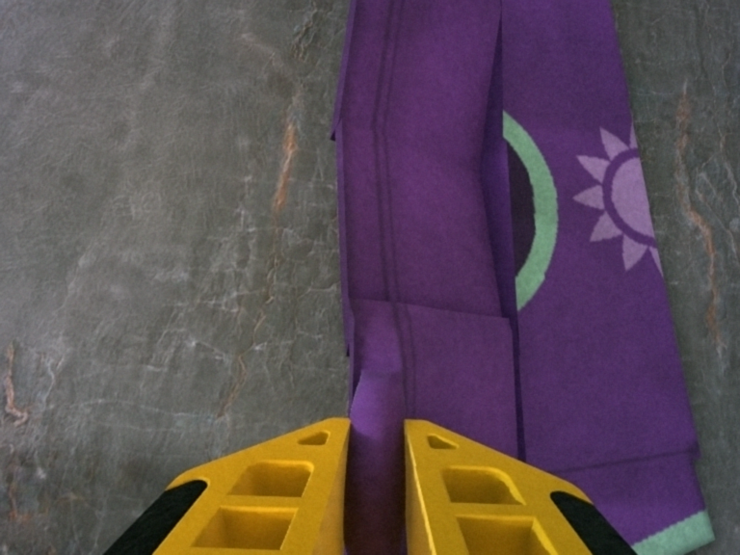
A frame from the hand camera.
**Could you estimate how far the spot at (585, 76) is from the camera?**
255 mm

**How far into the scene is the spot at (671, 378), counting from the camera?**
227 mm

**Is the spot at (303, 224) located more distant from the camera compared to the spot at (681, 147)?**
No

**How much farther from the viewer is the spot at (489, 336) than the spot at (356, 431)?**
55 mm

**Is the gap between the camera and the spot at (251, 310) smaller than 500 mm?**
Yes

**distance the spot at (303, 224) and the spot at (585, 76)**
199 mm

